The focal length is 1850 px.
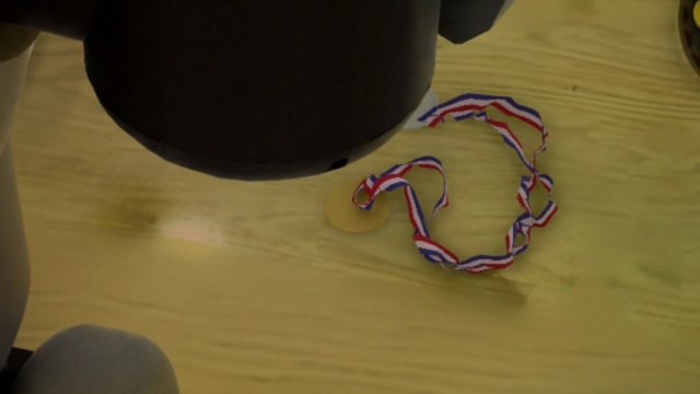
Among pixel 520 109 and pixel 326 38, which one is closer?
pixel 326 38

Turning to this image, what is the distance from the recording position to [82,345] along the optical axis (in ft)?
2.625

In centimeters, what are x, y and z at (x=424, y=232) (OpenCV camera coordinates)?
(4.4, 2.1, 108.0)

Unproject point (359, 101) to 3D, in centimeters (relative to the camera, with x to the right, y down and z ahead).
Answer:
(0.2, -2.5, 49.3)

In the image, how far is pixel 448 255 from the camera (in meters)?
1.067

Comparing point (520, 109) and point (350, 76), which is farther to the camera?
point (520, 109)

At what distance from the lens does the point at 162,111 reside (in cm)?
49.3

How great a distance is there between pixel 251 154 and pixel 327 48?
0.127 ft

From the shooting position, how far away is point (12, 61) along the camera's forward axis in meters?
0.599

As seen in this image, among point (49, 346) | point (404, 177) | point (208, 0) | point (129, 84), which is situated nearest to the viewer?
point (208, 0)

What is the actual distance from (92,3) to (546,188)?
641mm

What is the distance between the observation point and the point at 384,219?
43.15 inches

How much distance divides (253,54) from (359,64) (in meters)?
0.030

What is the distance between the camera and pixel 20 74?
2.041 feet

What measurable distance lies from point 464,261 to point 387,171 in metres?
0.084

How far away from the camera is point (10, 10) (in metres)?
0.505

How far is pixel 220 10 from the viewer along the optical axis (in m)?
0.465

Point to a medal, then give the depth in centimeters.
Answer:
(420, 236), 106.5 centimeters
